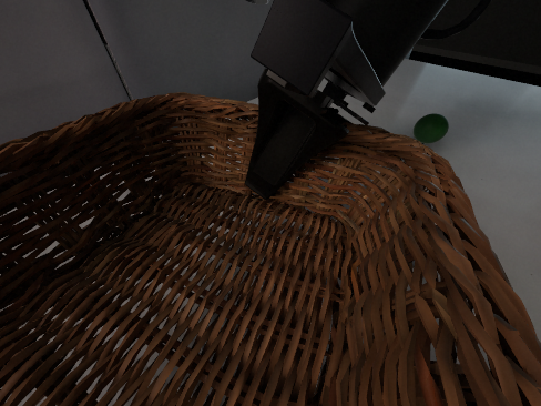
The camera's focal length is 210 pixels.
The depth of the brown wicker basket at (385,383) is 6 cm.
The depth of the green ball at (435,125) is 31 cm.
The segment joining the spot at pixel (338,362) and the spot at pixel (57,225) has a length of 15 cm.
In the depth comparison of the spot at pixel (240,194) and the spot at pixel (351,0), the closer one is the spot at pixel (351,0).
